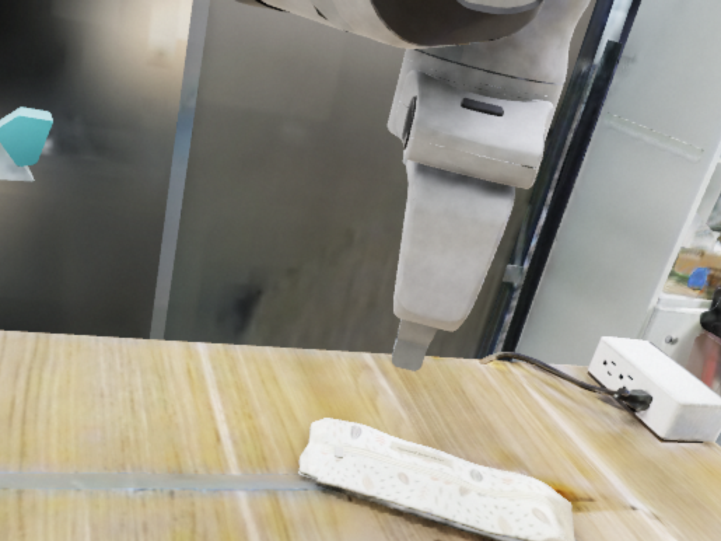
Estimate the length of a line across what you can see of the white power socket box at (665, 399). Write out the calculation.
True size ≈ 15.3 cm
Endpoints: (597, 346), (716, 438)
Size in the image = √((716 - 597)² + (438 - 346)²) = 150 px
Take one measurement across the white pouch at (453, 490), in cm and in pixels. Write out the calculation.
True size ≈ 21.4 cm
Endpoints: (308, 445), (573, 528)
Size in the image = √((573 - 308)² + (528 - 445)²) = 278 px
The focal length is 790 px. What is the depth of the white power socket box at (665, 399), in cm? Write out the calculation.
Depth = focal length · true size / size in the image = 790 · 15.3 / 150 = 80.6 cm
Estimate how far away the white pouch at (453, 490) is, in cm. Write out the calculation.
Depth = focal length · true size / size in the image = 790 · 21.4 / 278 = 60.8 cm
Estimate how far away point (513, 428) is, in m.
0.75
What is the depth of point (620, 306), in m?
1.98
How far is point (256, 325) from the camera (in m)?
2.13
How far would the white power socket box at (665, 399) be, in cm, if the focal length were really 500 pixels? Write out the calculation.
Depth = focal length · true size / size in the image = 500 · 15.3 / 150 = 51.0 cm
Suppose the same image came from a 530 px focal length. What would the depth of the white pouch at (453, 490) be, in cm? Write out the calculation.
Depth = focal length · true size / size in the image = 530 · 21.4 / 278 = 40.8 cm
